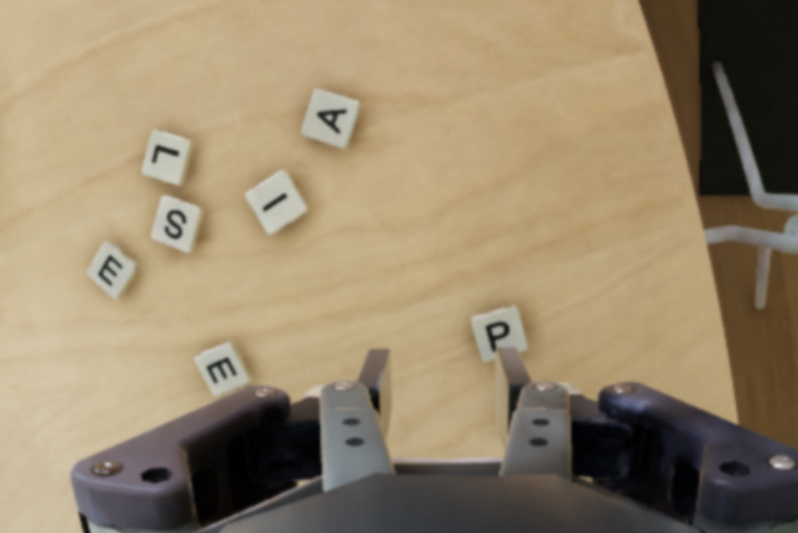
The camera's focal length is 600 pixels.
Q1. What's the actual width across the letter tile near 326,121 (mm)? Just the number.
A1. 19

